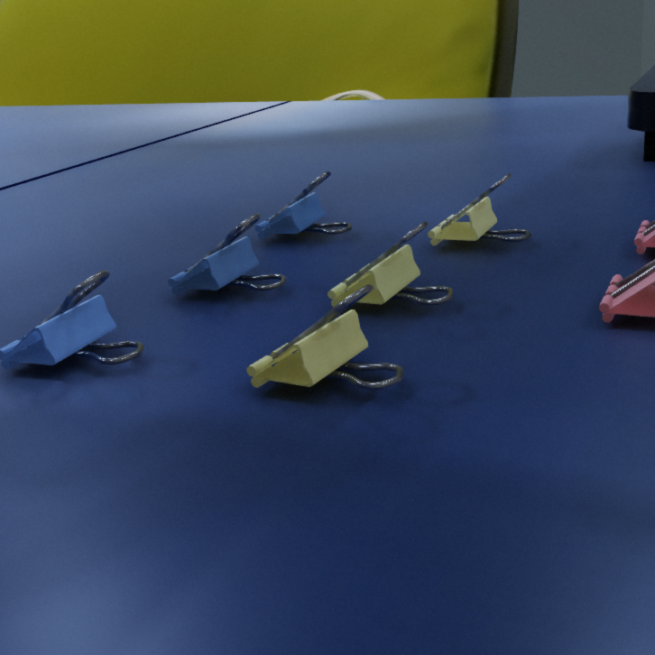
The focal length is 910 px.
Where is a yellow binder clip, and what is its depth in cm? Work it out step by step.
Position in the image: (319, 358)
Edge pixels: (250, 381), (366, 340)
Span in pixels = √((366 - 250)² + (381 - 340)²) = 123 px
Physical span ≈ 1.7 cm
Depth = focal length × physical span / span in pixels = 910 × 1.7 / 123 = 12.6 cm
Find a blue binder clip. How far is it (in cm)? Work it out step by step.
Position in the image: (234, 264)
Edge pixels: (171, 290), (255, 255)
Span in pixels = √((255 - 171)² + (290 - 255)²) = 91 px
Physical span ≈ 1.7 cm
Depth = focal length × physical span / span in pixels = 910 × 1.7 / 91 = 17.0 cm
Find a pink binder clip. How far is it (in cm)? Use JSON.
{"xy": [651, 235], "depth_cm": 16.4}
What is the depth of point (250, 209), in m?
0.222
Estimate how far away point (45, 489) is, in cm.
9.9
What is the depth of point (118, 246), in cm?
19.6
